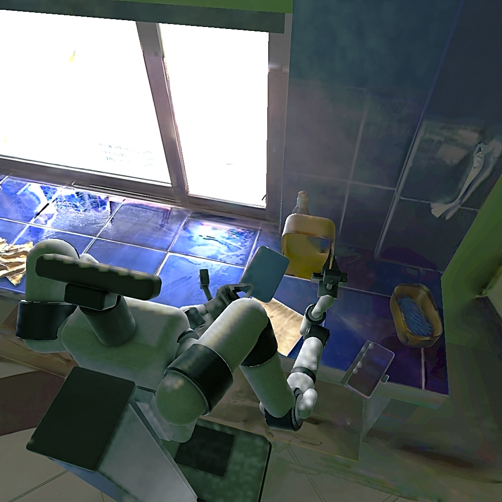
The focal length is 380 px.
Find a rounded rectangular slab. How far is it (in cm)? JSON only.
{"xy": [354, 380], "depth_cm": 106.3}
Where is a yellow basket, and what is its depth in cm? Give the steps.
Location: (400, 289)
Endpoints: (407, 282), (424, 347)
Size in the image = √((424 - 407)² + (347 - 282)²) = 67 px
Physical size ≈ 20.4 cm
Distance from the camera = focal length × physical size / size in the image = 380 × 20.4 / 67 = 115.7 cm
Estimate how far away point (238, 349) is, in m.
0.627
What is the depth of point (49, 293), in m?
0.648
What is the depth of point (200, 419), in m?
1.555
